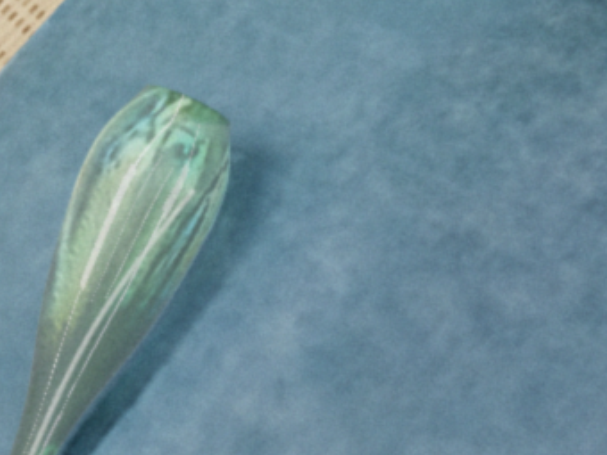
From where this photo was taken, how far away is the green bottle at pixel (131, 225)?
In this image, the depth of the green bottle at pixel (131, 225) is roughly 589 mm.
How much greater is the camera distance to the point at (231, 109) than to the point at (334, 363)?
From the camera, the point at (231, 109) is more distant than the point at (334, 363) by 120 mm.
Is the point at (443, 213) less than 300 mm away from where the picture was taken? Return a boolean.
false
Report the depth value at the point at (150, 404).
The image puts the point at (150, 404) at a depth of 620 mm.
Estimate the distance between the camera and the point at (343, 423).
The point at (343, 423) appears at a camera distance of 563 mm.
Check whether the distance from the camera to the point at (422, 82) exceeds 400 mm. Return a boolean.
true
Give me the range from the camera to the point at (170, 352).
Along the camera's viewing axis, the point at (170, 352) is 631 mm out.
